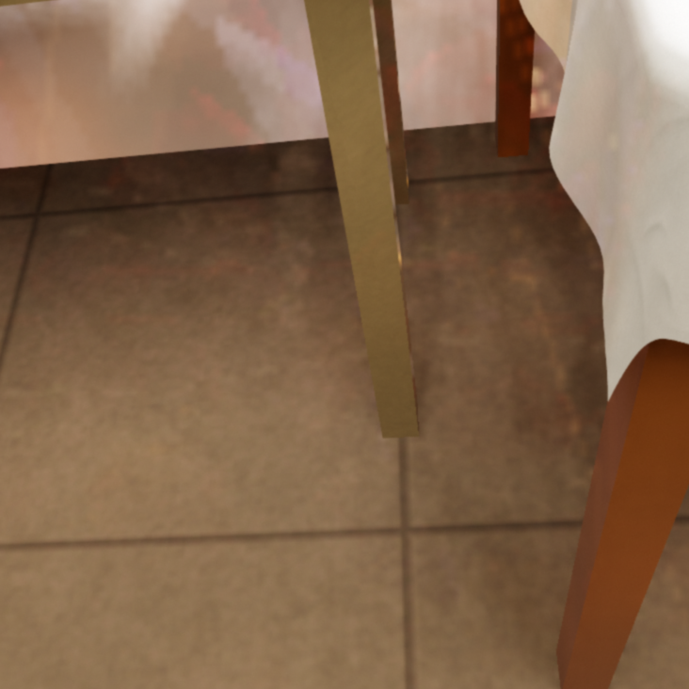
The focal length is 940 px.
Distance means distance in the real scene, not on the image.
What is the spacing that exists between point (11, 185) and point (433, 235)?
0.620 meters

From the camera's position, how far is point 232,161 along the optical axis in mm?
1323

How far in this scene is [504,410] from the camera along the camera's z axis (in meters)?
1.037

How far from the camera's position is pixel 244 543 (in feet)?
3.221

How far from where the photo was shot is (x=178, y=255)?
48.51 inches

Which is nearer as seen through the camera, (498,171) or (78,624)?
(78,624)

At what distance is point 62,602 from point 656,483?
68.0cm

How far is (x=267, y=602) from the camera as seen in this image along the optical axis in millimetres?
941

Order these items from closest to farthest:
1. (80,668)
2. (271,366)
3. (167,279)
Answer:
(80,668) → (271,366) → (167,279)

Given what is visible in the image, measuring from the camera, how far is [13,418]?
3.650ft

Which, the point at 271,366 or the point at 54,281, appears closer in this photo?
the point at 271,366

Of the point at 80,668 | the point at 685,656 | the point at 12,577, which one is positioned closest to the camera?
the point at 685,656

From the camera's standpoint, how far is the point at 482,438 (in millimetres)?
1020

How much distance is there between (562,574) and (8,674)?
563 millimetres

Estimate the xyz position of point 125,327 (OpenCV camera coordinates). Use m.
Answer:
(-0.275, -0.022, 1.173)

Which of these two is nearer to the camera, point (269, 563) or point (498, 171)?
point (269, 563)

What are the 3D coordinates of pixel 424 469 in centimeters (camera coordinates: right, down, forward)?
(8.5, 13.4, 100.7)

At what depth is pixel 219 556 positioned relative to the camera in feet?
3.203

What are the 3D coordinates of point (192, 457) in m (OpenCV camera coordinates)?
(-0.172, 0.128, 1.050)

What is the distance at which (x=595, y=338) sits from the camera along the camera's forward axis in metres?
1.077

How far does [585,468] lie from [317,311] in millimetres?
372

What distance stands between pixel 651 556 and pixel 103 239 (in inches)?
35.23

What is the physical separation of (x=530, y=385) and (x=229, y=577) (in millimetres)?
391
